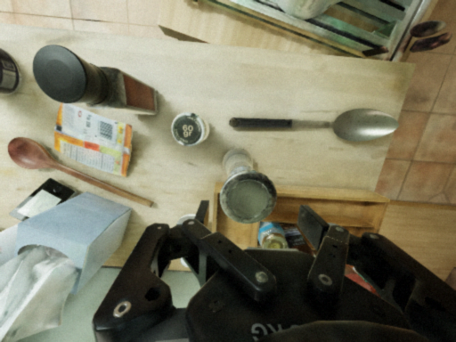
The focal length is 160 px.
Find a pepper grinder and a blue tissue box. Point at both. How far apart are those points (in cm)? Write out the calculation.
Pepper grinder: at (248, 187), depth ~ 18.0 cm
Blue tissue box: at (77, 218), depth ~ 30.5 cm
Difference in the image plane ~ 30.9 cm
Depth difference = 30.5 - 18.0 = 12.5 cm
Straight-line distance = sqrt(difference in the image plane**2 + depth difference**2) = sqrt(30.9**2 + 12.5**2) = 33.3 cm
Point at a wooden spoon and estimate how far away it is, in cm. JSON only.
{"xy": [30, 150], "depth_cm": 35.2}
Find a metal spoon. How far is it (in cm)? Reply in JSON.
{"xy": [354, 126], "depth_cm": 34.0}
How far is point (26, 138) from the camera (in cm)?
33.3
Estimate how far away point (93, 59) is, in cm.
31.3
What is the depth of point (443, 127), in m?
1.250
